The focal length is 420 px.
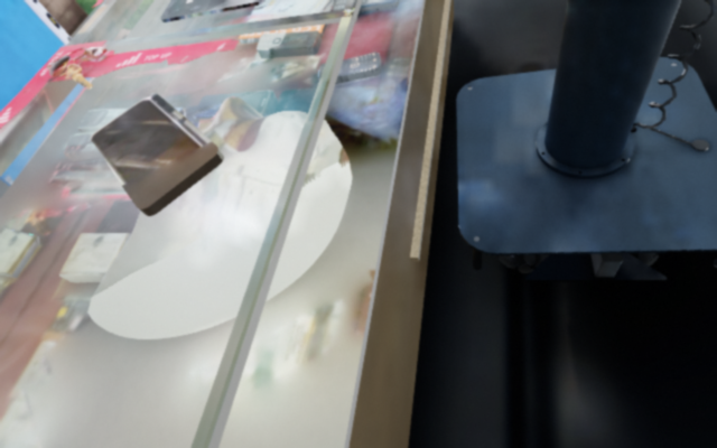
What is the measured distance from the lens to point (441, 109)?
1.393m

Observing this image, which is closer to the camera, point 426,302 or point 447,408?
point 447,408

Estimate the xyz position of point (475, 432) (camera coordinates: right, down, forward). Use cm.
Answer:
(24.7, 44.2, 89.3)

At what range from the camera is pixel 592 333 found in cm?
94.6

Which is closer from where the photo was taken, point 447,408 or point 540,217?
point 540,217

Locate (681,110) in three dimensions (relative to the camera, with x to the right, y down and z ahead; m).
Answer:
(0.693, -0.244, 0.906)

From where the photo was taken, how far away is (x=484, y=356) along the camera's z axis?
973 millimetres

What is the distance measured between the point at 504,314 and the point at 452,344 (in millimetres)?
147

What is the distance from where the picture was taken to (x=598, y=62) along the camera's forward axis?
2.209ft

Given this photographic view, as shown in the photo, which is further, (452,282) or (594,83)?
(452,282)

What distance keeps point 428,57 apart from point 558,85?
0.397m

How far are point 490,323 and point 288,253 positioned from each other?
707 mm

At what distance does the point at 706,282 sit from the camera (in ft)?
3.106

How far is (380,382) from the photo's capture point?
0.660 m

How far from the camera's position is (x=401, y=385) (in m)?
0.825

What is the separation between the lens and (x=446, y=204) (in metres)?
1.231

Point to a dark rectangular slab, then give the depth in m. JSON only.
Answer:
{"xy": [158, 132], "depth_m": 0.430}

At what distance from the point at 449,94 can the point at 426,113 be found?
47.8 centimetres
